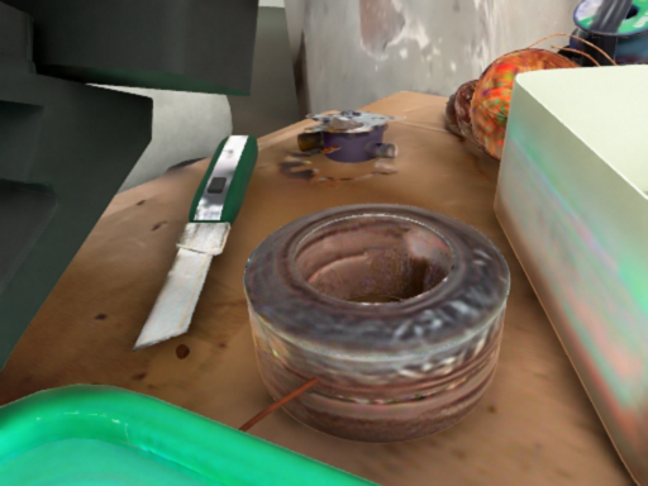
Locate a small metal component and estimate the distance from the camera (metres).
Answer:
[362, 134], 0.313 metres

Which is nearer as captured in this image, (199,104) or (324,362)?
(324,362)

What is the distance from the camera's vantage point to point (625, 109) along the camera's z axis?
0.238 metres

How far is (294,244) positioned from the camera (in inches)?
6.76

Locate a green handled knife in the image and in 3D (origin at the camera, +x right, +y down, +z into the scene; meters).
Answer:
(177, 309), at (-0.057, 0.026, 0.194)

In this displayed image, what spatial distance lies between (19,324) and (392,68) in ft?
1.461

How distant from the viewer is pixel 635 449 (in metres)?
0.127

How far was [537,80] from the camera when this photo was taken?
0.761 ft

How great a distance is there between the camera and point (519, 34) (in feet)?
1.505

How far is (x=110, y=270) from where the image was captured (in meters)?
0.235

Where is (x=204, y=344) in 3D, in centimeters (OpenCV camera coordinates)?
(-4.5, 3.9, 18.7)

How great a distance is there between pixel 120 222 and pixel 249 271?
0.146m

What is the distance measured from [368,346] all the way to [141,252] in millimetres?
158

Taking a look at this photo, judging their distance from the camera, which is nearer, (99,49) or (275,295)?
(99,49)

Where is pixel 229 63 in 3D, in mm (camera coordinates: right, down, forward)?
(-12, -23, 62)

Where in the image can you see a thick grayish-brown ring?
(406,392)

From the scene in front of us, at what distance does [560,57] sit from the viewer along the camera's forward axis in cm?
30.5

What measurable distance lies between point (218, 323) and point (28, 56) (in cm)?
15.0

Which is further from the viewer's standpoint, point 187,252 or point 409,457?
point 187,252

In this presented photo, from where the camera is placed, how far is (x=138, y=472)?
0.275 feet
